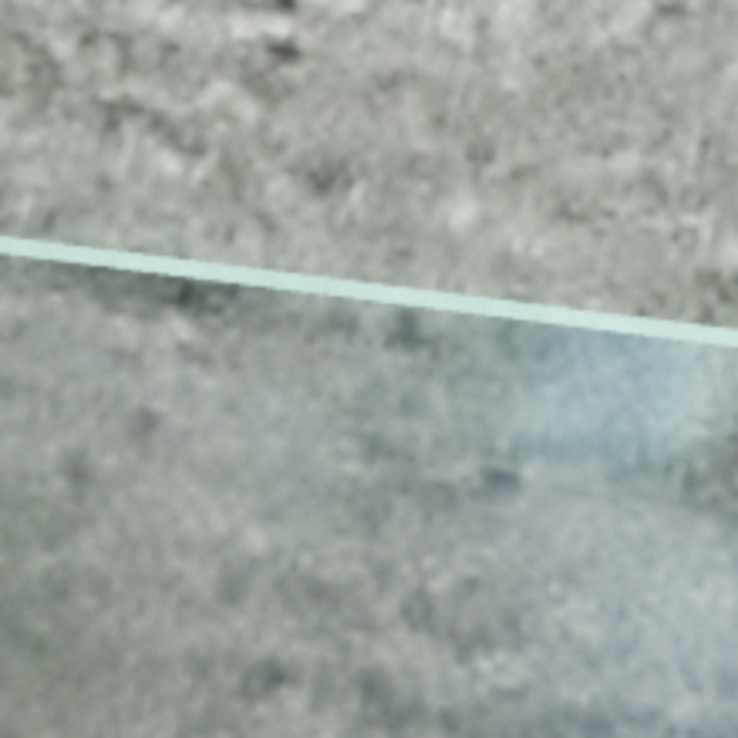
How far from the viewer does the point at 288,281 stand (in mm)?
131

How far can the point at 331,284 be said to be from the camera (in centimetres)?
13.1

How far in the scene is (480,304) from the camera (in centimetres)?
12.9

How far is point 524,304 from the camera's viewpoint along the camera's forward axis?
12.9 cm

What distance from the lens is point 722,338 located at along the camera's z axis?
0.415 feet
